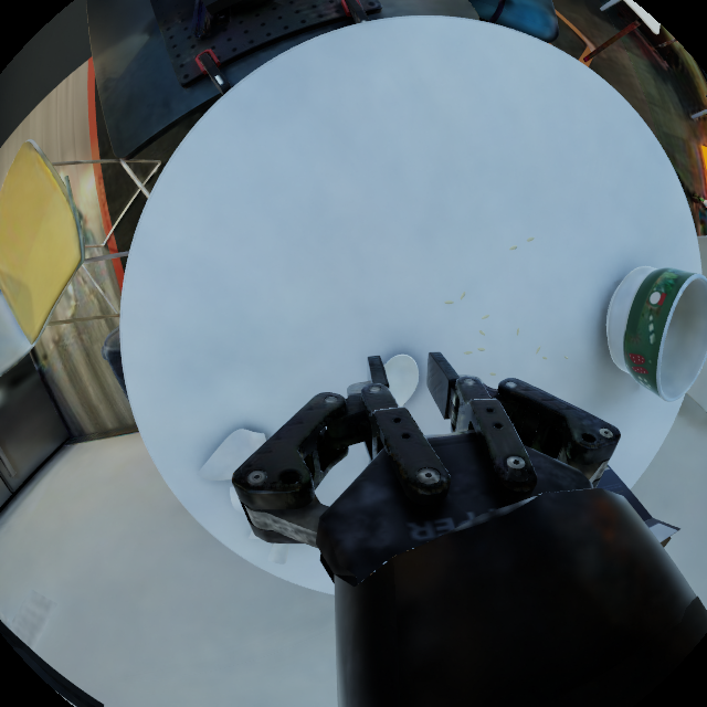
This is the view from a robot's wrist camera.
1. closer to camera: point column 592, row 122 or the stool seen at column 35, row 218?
Point column 592, row 122.
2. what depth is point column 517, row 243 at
217 mm.
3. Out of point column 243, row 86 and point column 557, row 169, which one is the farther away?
Point column 557, row 169.
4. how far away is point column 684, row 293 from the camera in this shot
181 mm.
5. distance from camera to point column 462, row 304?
233 mm.
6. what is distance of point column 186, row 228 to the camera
204 mm.
